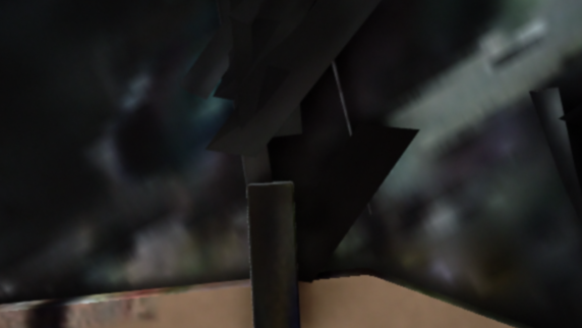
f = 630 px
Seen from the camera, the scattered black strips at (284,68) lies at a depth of 0.146 m.
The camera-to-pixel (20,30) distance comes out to 0.147 m.
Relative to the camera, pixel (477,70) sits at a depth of 0.151 m.
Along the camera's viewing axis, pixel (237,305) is 0.157 m out.
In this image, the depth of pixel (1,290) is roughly 0.159 m.
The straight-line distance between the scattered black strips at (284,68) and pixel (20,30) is 0.063 m.
